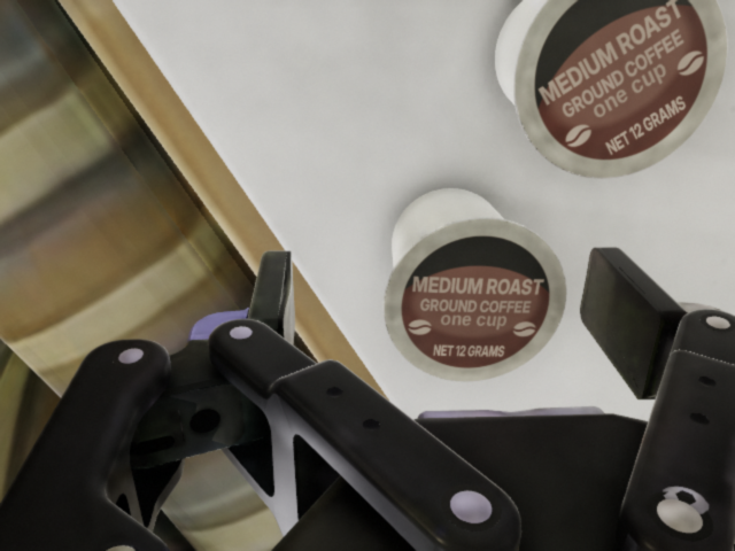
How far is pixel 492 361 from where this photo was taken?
17.7cm

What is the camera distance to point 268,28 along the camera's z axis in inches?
7.08

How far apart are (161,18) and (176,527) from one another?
0.273 metres

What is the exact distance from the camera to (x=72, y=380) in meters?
0.102

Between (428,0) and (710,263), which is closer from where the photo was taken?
(428,0)

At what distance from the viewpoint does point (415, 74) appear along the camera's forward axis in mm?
188

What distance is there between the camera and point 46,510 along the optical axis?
78 mm

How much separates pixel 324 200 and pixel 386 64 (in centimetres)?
4.6

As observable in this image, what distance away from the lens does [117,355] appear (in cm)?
10.8

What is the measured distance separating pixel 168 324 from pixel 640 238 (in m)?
0.189

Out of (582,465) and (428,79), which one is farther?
(428,79)

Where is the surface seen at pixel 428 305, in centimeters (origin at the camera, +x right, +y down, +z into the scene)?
(1.6, 0.8, 16.8)

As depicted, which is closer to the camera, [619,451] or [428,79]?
[619,451]

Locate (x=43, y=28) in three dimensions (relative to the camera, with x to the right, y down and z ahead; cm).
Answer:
(-11.9, -9.1, 23.1)

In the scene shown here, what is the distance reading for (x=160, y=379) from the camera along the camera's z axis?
0.347ft

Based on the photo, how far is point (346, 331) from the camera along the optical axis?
224 mm
